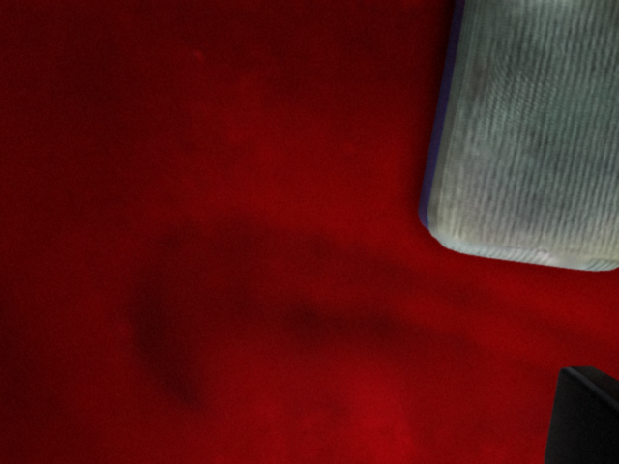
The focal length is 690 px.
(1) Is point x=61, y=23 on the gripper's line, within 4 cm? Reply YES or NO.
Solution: NO
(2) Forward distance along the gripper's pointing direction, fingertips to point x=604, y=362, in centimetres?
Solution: ~8.0 cm
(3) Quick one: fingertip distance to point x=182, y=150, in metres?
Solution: ~0.099 m
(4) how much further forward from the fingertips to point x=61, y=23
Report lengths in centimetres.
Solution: ~9.9 cm
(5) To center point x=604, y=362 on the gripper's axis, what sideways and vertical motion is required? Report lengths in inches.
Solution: Right by 4.0 in and down by 1.6 in
